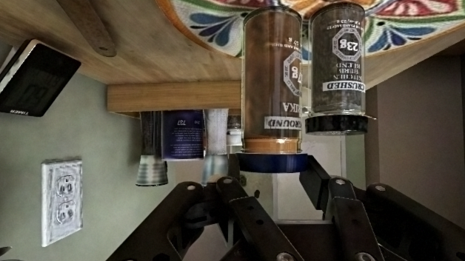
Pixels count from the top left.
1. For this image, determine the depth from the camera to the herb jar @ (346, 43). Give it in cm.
18.2 centimeters
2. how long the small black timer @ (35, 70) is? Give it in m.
0.091 meters
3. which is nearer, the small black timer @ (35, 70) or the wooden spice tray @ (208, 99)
the small black timer
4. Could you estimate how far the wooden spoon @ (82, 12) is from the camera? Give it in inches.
7.5 inches
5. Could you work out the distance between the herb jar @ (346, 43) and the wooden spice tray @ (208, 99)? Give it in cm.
28.4 centimeters
